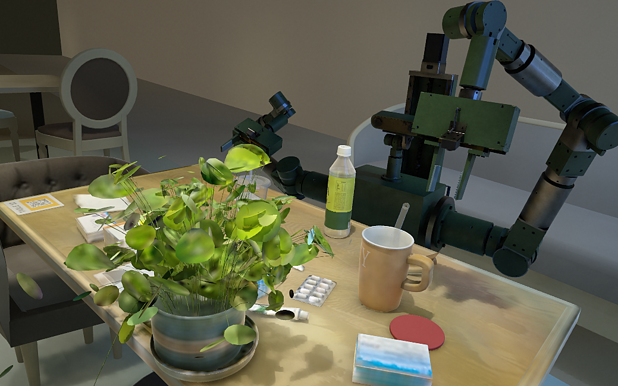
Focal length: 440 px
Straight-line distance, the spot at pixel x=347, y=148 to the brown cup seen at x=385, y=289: 13.9 inches.
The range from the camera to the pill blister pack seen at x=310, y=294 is 31.6 inches.
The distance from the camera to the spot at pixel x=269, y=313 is 28.7 inches.
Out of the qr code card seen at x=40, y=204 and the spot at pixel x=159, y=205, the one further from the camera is the qr code card seen at x=40, y=204.
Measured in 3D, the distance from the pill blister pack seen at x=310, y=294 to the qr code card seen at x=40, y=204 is 29.6 inches.
